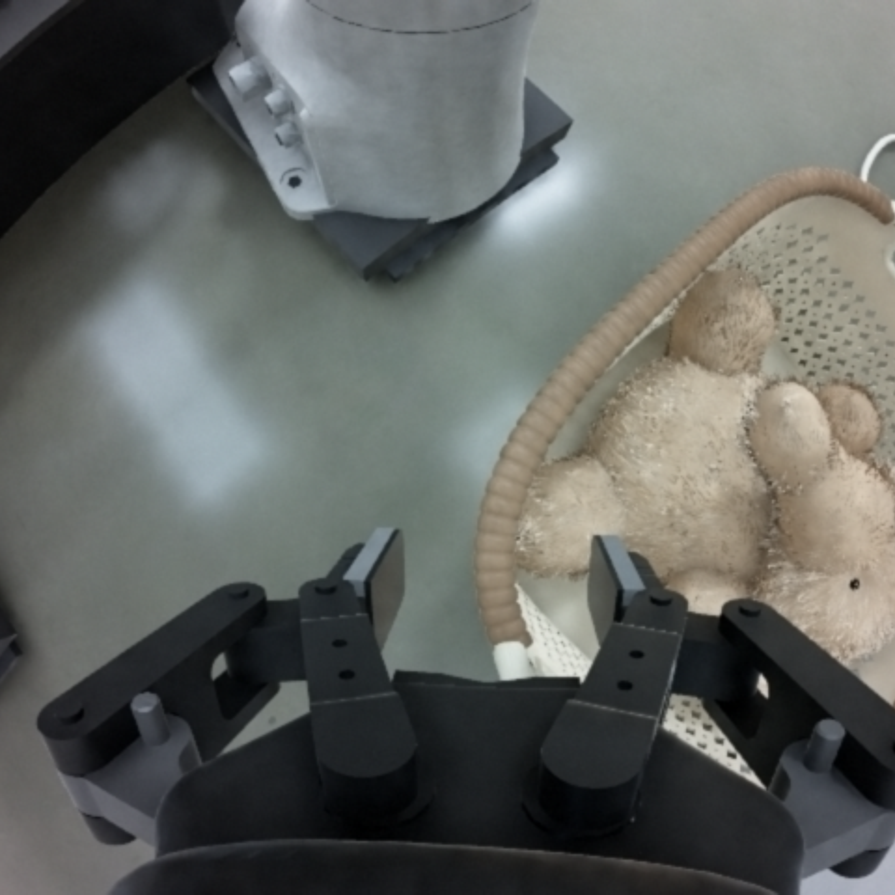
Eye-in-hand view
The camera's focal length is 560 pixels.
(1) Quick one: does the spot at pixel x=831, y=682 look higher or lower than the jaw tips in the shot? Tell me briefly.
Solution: In the shot, the spot at pixel x=831, y=682 appears lower than the jaw tips.
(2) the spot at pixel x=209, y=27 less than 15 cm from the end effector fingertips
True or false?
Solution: False.
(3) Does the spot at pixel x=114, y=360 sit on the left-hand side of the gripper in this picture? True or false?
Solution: True.
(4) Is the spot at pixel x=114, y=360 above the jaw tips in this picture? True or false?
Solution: True.
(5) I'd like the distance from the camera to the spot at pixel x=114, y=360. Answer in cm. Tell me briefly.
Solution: 30.0 cm, roughly.
